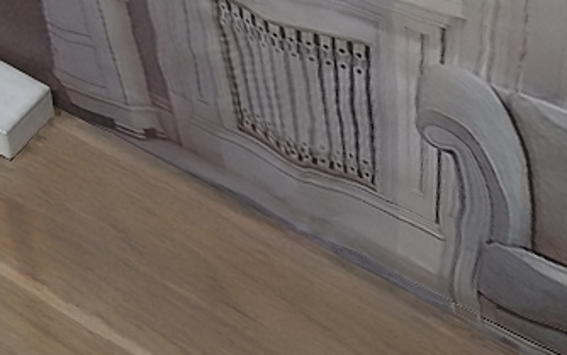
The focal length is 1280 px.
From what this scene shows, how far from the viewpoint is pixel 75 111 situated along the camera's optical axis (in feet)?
4.156

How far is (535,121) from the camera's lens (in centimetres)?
88.6

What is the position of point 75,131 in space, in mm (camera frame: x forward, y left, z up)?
(1267, 208, 46)

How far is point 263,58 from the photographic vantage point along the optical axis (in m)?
0.999

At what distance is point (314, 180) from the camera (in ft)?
3.648

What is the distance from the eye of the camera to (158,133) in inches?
48.04

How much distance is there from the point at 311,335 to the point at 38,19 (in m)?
0.382

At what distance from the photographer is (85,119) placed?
1.270m

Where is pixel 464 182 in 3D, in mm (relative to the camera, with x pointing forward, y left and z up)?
(994, -138, -4)

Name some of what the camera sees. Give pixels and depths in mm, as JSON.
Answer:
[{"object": "white power outlet box", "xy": [2, 104], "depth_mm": 1224}]

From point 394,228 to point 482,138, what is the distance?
18.8 cm

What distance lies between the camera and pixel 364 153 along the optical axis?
41.21 inches

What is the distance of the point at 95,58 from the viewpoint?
117.0 cm
